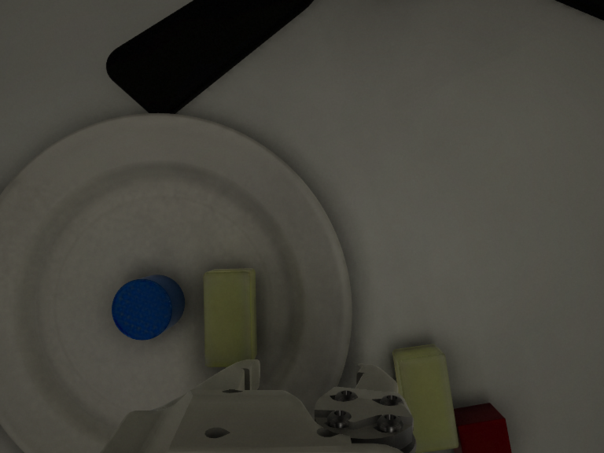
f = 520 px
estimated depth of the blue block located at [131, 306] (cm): 21.9
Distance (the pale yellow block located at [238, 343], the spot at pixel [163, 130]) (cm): 9.8
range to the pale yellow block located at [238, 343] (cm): 21.9
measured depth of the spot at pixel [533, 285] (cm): 23.7
